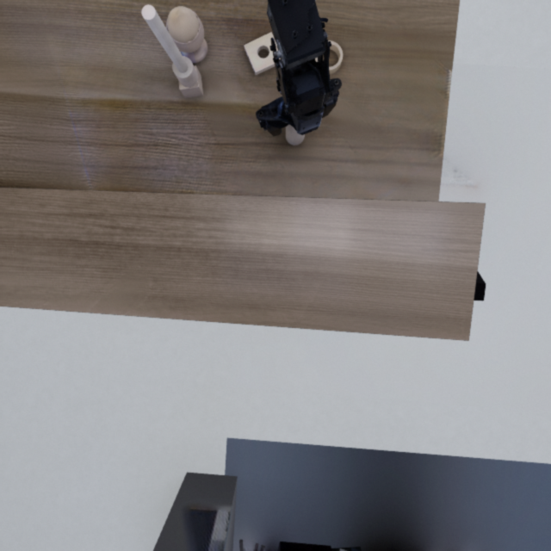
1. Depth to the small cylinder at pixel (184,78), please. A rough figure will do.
0.49 m.
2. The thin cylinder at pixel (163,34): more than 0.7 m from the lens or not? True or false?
False.
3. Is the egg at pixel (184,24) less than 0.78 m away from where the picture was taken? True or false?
True.
